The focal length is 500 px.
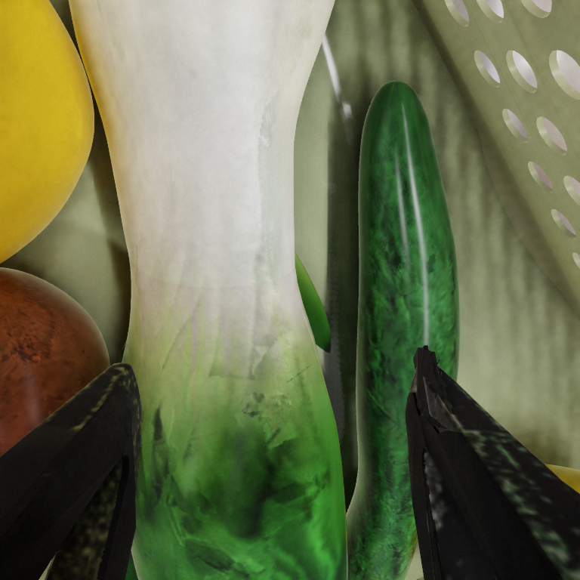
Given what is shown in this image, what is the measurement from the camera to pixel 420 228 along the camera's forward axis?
11.5cm

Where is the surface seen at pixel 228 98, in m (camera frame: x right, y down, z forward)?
(-0.011, -0.033, 0.087)

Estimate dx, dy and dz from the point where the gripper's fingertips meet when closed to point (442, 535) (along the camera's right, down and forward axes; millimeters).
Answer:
(26, 19, -15)

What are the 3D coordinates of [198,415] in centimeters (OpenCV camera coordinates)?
(-2.0, 2.8, 11.1)

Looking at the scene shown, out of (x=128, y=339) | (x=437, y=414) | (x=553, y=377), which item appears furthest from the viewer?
(x=553, y=377)

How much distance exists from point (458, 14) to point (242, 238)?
6.8 cm

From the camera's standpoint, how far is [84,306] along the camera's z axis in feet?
0.487

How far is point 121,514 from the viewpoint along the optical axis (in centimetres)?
8.0

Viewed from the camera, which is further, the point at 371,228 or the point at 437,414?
the point at 371,228

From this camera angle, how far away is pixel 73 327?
11.4 cm

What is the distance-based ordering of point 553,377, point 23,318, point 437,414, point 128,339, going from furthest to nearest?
point 553,377 > point 128,339 > point 23,318 > point 437,414

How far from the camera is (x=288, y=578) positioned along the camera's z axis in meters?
0.131

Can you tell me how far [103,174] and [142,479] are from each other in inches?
3.03

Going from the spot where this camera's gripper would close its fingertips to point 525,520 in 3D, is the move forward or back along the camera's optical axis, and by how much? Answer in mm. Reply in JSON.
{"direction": "back", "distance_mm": 43}

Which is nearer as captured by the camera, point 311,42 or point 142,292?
point 311,42

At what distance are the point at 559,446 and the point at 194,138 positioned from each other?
169mm

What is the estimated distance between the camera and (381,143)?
11.1cm

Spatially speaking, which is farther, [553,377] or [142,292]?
[553,377]

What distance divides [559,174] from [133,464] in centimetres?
10.5

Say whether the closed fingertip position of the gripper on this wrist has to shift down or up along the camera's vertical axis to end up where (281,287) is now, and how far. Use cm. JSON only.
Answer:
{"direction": "up", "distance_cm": 1.9}

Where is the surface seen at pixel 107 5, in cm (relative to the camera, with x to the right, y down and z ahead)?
(-3.0, -4.6, 8.2)

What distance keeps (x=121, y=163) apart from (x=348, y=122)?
0.057 meters

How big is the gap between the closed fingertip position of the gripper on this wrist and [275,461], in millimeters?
34

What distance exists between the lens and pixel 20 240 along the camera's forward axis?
10.1cm

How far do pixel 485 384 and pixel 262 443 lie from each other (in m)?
0.087

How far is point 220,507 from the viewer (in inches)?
4.52

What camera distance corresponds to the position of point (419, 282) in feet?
0.392
